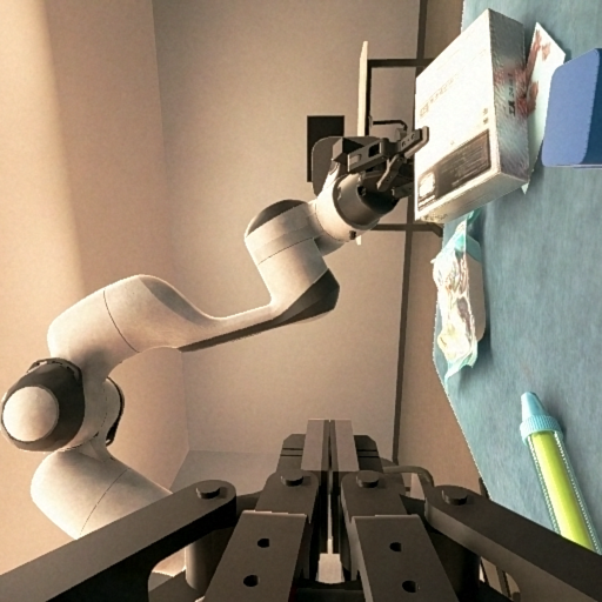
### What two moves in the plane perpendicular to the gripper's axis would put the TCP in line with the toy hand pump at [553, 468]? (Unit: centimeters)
right 17.3 centimeters and down 11.0 centimeters

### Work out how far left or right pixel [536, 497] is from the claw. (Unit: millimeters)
right 195 millimeters

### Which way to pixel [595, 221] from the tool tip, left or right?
right

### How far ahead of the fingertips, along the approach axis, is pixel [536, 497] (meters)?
0.292 meters

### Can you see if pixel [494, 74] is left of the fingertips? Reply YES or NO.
NO

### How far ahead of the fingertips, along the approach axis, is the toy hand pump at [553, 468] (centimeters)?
21.9 centimeters

